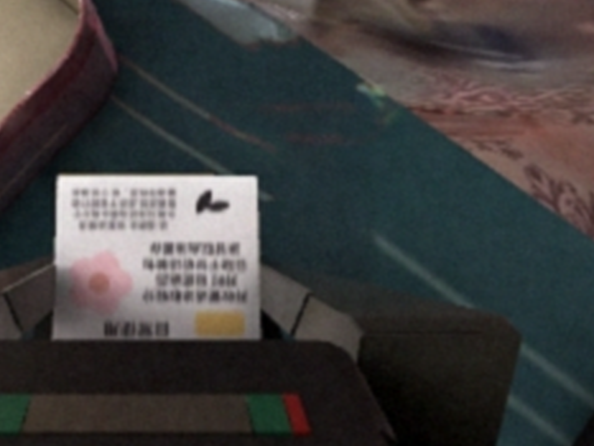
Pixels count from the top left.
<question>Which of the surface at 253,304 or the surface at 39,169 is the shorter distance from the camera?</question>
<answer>the surface at 253,304</answer>
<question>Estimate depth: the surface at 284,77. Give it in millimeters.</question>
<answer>200mm</answer>
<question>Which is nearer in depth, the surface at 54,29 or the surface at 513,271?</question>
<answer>the surface at 54,29</answer>
